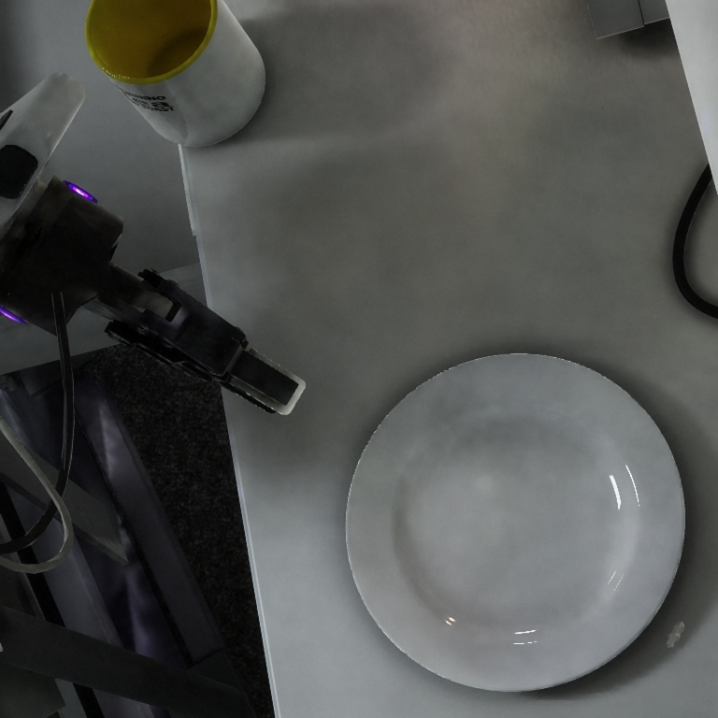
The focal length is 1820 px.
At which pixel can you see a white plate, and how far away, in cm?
(507,567), 100.3 cm

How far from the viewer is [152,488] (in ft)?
6.564

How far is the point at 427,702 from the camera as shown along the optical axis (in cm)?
99.8

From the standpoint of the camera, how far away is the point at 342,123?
43.72 inches

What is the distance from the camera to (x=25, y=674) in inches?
61.63

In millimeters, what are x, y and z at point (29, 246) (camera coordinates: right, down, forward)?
(-170, -58, 940)

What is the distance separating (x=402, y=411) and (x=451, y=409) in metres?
0.028

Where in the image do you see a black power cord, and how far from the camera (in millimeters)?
[703, 186], 1034 millimeters

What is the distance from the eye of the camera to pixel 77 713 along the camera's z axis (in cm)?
180.8

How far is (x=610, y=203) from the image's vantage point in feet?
3.454

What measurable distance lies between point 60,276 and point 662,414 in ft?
1.112

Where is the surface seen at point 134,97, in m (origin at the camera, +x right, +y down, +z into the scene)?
(-0.132, -0.154, 1.070)

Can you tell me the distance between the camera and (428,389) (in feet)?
3.374

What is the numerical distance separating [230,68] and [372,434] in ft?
0.762

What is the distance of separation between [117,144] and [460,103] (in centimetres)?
37.2

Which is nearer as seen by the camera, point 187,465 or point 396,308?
point 396,308

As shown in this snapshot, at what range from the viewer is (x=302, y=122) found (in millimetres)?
1118

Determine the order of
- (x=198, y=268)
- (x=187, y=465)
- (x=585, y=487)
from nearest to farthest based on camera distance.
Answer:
(x=585, y=487) < (x=198, y=268) < (x=187, y=465)

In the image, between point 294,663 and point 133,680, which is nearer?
point 294,663
